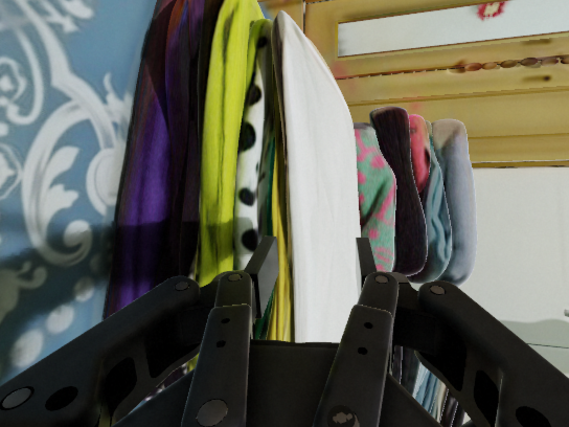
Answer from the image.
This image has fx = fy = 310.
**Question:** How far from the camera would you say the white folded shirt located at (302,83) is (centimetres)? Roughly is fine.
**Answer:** About 23 centimetres

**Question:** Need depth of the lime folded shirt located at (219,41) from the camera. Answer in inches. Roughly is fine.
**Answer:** About 8 inches

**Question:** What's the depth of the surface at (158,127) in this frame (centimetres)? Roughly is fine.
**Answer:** About 22 centimetres

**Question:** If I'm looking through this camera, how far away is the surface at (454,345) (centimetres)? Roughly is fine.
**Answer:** About 11 centimetres

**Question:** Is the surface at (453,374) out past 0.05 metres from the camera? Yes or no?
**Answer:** Yes

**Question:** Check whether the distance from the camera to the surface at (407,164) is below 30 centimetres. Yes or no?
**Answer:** No

